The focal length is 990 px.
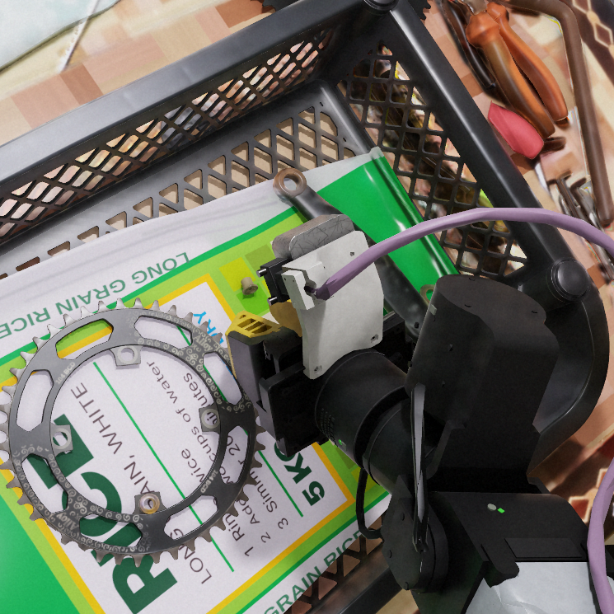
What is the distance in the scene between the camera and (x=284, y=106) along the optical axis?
745 millimetres

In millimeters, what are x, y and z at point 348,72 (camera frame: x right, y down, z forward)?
(31, -173, 732)

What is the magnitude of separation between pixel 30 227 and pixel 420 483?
1.074 feet

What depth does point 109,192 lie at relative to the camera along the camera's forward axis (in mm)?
679

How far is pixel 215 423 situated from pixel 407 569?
25.1 cm

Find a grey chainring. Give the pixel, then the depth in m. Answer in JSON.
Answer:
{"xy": [227, 416], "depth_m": 0.664}

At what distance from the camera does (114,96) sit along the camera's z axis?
0.59m

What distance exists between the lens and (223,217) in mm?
703

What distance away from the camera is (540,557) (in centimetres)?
41.8

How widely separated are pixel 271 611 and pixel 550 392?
266mm

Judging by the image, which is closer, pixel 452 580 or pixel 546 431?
pixel 452 580

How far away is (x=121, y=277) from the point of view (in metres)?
0.67

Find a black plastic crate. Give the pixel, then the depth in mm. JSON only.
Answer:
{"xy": [343, 5], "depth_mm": 668}

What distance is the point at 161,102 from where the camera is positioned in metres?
0.60

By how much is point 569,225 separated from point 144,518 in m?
0.32

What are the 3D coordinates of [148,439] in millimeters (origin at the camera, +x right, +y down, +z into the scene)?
(-103, 87, 646)

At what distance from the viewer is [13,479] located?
0.61 metres

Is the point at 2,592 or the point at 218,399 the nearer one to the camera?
the point at 2,592

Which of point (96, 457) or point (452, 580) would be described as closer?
point (452, 580)

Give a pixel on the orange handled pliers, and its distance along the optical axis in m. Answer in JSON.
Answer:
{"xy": [492, 39], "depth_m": 0.813}
